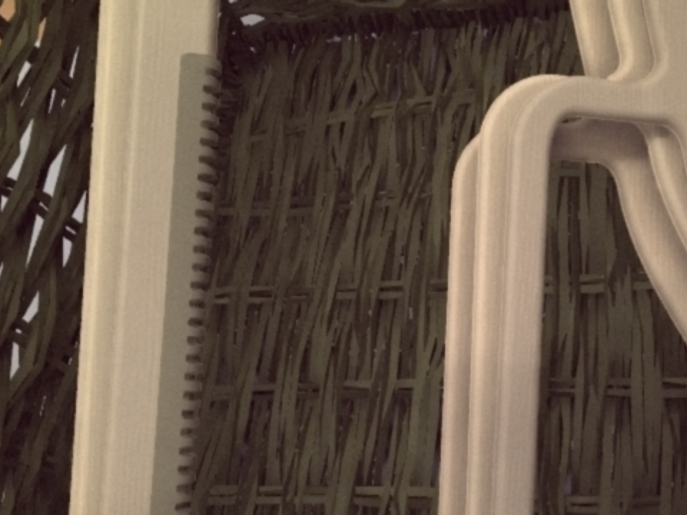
estimated 3D distance, the spot at (106, 495) to the spot at (221, 129)	178 mm
spatial distance the spot at (508, 479) to the spot at (358, 193)	139 mm
larger camera distance the spot at (106, 495) or the spot at (587, 507)	The spot at (587, 507)
true distance the spot at (458, 485) to the spot at (587, 507)	74 mm
the spot at (508, 479) z distance from camera	140 mm
further back: the spot at (221, 129) or the spot at (458, 485)	The spot at (221, 129)
